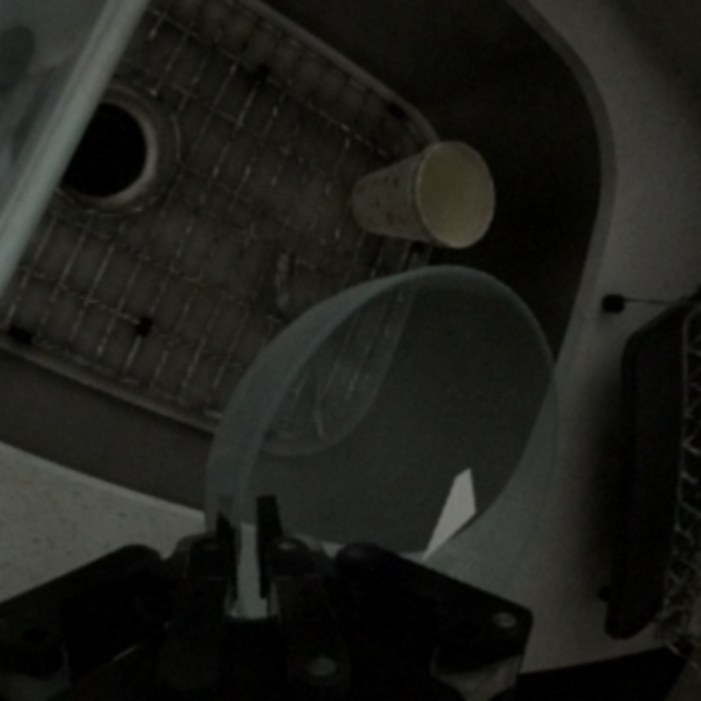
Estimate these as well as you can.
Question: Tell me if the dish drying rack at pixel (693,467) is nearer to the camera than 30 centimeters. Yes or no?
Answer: No.

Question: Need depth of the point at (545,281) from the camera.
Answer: 48.4 centimeters.

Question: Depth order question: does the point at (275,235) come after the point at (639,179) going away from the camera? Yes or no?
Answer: Yes.

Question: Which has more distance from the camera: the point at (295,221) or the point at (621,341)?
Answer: The point at (295,221).

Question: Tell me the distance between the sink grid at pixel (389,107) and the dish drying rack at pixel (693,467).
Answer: 47.0 centimeters.

